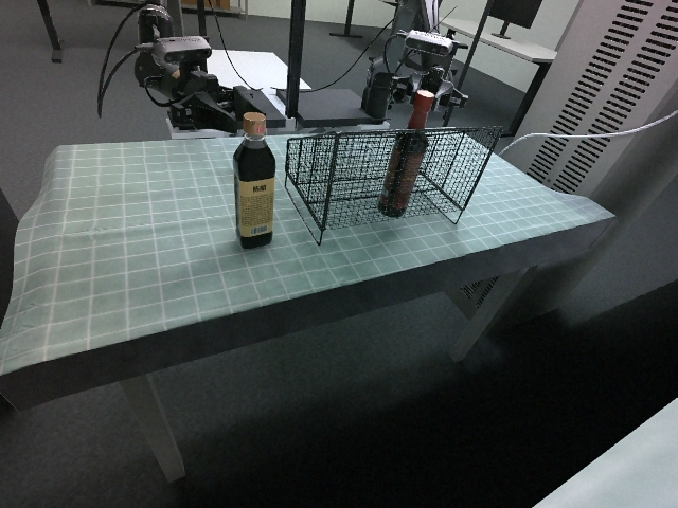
Query: What's the camera's distance to the black wire rack seen at <329, 176>?
(1) 190.4 inches
(2) 23.4 inches
(3) 94.6 inches
(4) 47.0 inches
Result: (2)
Query: What's the camera's distance to the dark vinegar bottle seen at <248, 171>?
(1) 37.4 inches
(2) 21.9 inches
(3) 12.8 inches
Result: (2)
Query: width of the dark vinegar bottle seen at <248, 171>?
(1) 2.6 inches
(2) 5.2 inches
Result: (1)
Query: Looking at this picture, how long is the dark vinegar bottle seen at <248, 171>?
(1) 9.4 inches
(2) 4.8 inches
(3) 2.4 inches
(4) 1.2 inches
Result: (1)
Query: Any idea how far the dark vinegar bottle seen at <248, 171> is from the black wire rack seen at <329, 176>?
(1) 9.4 inches
(2) 1.6 inches
(3) 5.2 inches
(4) 2.9 inches
Result: (3)
